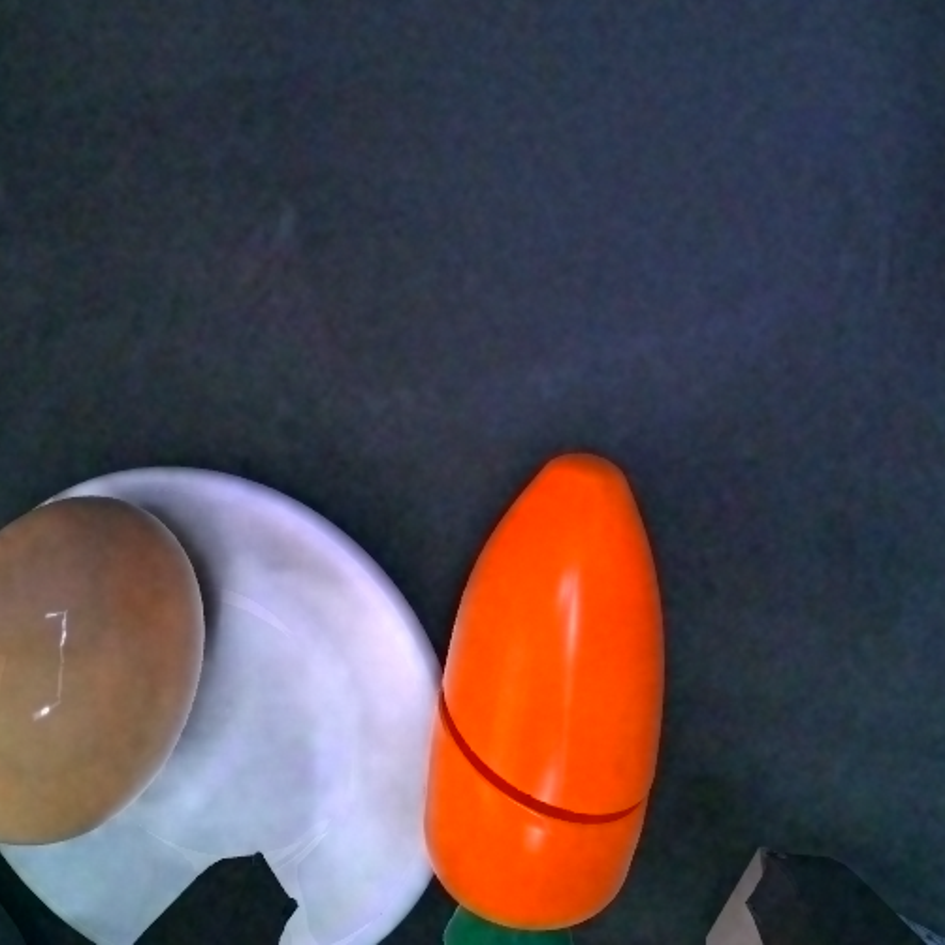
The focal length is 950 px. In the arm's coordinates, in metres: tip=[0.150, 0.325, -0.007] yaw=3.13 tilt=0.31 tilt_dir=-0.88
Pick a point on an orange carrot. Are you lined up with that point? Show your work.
Orange carrot: pixel (535, 740)
Going straight down, the gripper lands at: (546, 766)
Error right in the picture ≈ -0.001 m
Error up in the picture ≈ 0.003 m
Picture right, in the arm's axes = (cos(yaw), sin(yaw)) = (cos(3.13), sin(3.13)) = (-1.000, 0.012)
Picture up, in the arm's axes = (-sin(yaw), cos(yaw)) = (-0.012, -1.000)
Move = error right · picture right + error up · picture up = -0.001 · (-1.000, 0.012) + 0.003 · (-0.012, -1.000) = (0.001, -0.003) m
Goal = tip + move = (0.150, 0.325) + (0.001, -0.003) = (0.151, 0.322) m
Length of the move = √(0.001² + (-0.003)²) = 0.003 m
Lined up (within 0.02 m)? 0.003 < 0.02, so yes
